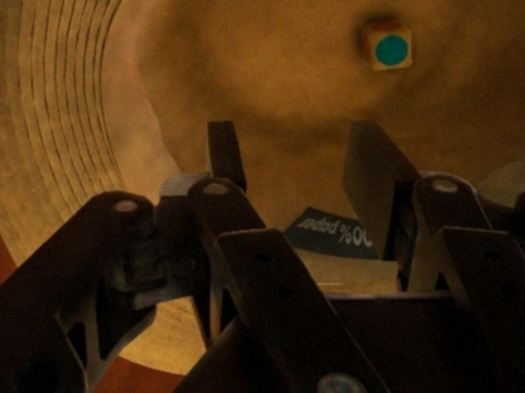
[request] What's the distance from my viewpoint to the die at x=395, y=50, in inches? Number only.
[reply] 12.0
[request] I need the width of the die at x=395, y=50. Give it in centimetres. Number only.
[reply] 2.4
